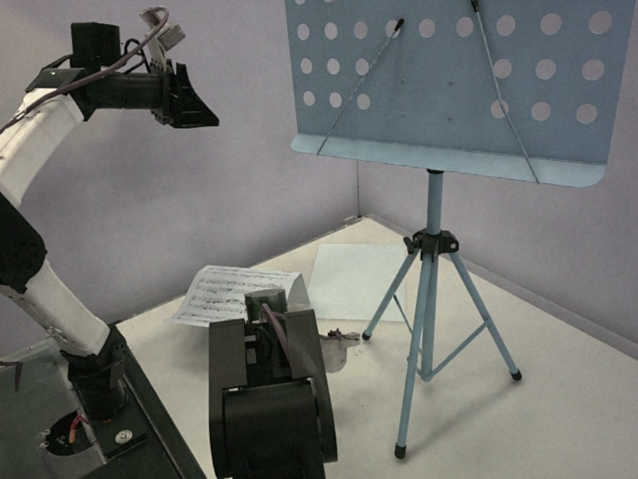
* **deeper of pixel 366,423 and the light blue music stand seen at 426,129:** pixel 366,423
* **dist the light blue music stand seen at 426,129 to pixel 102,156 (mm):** 669
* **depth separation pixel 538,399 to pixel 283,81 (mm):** 337
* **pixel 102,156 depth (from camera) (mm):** 1016
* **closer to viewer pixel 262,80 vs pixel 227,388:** pixel 227,388
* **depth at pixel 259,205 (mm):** 1292
